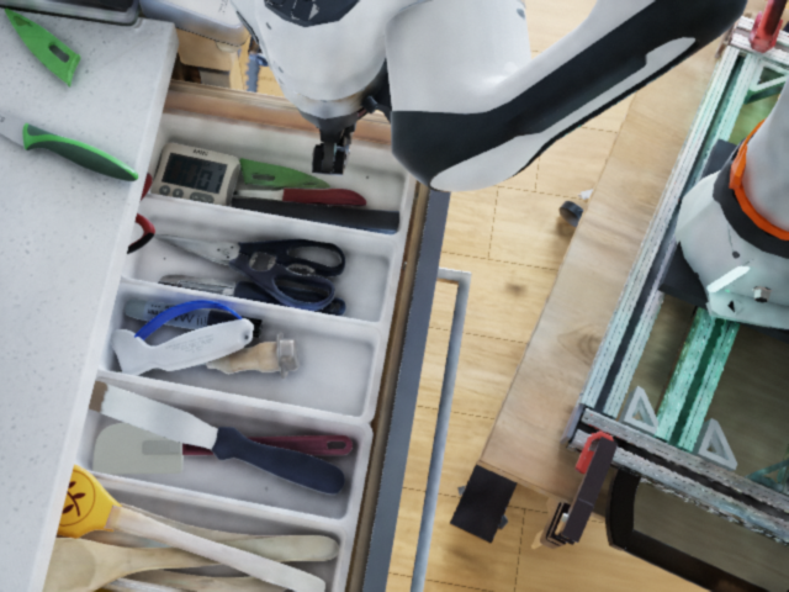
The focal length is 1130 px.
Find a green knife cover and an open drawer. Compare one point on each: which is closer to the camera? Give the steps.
Green knife cover: at (294, 179), depth ≈ 117.7 cm
Open drawer: at (385, 450), depth ≈ 101.1 cm
Comparison: 101.1 < 117.7
Closer to the camera: open drawer
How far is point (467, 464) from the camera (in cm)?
183.8
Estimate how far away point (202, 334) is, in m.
1.093
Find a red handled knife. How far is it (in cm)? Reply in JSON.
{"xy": [297, 197], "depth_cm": 116.9}
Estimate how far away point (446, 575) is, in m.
1.787
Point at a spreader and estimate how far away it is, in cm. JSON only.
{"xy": [184, 431], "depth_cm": 107.6}
